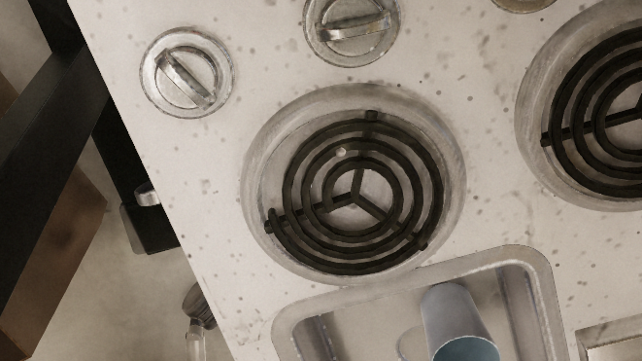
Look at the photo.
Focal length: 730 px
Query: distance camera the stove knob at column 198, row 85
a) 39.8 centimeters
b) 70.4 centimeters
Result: a)
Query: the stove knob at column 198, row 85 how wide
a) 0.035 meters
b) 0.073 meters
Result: a)
